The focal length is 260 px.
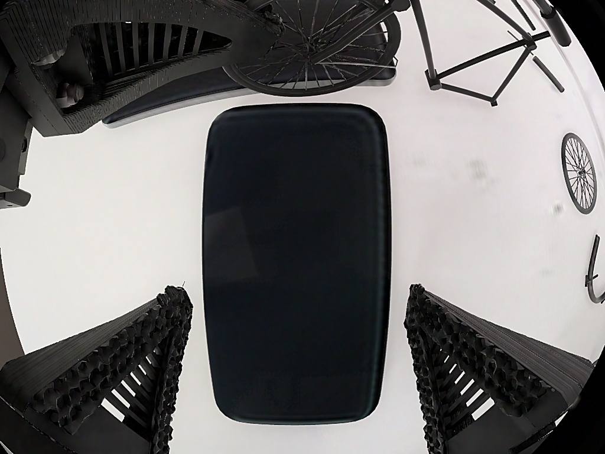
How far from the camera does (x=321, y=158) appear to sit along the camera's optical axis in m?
0.10

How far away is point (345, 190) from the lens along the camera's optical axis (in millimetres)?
103

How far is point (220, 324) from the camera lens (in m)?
0.10

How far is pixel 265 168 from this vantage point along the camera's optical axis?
10.2 centimetres

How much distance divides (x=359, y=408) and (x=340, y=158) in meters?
0.12

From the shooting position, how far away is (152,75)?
0.06m

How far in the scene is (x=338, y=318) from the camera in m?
0.10

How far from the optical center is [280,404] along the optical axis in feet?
0.32

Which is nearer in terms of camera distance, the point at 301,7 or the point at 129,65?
the point at 129,65

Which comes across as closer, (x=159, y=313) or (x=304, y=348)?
(x=159, y=313)

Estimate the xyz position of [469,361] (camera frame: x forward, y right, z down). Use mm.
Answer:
(53, 46, 37)

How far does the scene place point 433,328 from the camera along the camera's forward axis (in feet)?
0.25

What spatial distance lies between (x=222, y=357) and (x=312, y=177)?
0.285 ft

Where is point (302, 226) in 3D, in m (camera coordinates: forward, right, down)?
(0.102, 0.000, 0.000)

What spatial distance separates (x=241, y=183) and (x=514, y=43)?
136 mm

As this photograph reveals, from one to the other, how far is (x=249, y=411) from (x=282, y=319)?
52mm
